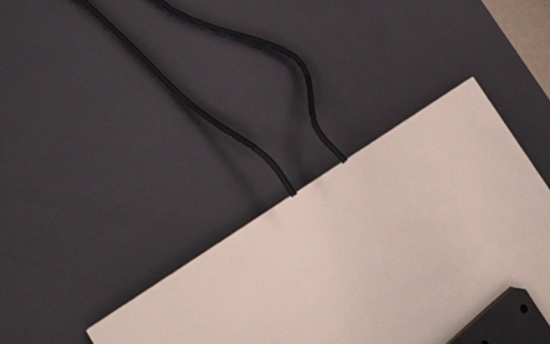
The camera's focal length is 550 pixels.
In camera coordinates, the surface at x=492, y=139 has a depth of 16.0 in.
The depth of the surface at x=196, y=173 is 14.0 in.
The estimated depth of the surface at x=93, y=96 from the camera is 13.7 in.
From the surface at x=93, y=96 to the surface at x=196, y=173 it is 3.2 in.
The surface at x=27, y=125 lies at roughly 13.1 in from the camera.
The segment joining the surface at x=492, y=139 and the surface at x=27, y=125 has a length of 12.7 in.
